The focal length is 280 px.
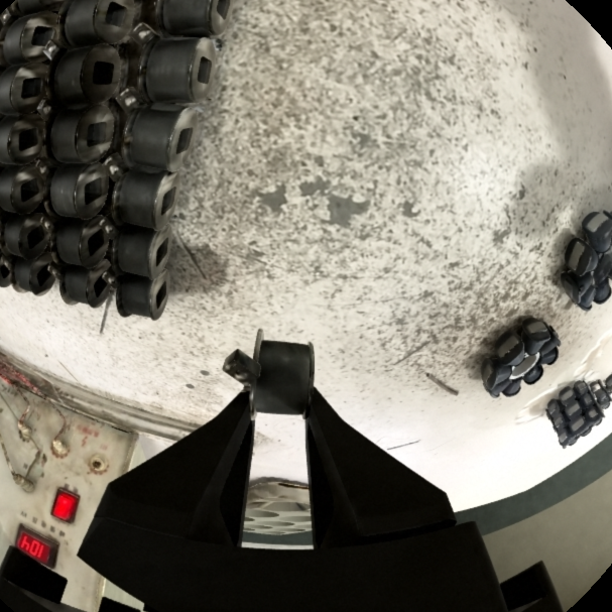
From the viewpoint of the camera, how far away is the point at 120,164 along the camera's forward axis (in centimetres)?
8.9

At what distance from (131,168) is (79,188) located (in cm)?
2.9

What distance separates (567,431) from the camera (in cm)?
26.0

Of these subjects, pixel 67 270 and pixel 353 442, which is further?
pixel 67 270

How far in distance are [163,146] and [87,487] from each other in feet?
1.042

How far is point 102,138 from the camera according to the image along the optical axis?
0.312 ft

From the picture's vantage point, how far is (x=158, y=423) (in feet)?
0.872

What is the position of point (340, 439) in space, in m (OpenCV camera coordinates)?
(0.009, 0.034, 0.066)

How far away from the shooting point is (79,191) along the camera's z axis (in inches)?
3.64

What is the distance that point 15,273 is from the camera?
0.371 ft

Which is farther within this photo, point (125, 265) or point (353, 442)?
point (125, 265)

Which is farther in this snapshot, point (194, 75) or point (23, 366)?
point (23, 366)

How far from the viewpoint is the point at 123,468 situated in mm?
223

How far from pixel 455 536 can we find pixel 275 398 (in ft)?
0.236

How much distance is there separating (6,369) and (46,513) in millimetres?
191

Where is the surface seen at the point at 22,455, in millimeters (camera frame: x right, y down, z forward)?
(-307, 165, 165)

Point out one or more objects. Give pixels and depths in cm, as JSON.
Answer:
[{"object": "black coil", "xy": [154, 206], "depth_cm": 10.0}]

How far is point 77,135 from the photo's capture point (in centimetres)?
7.5
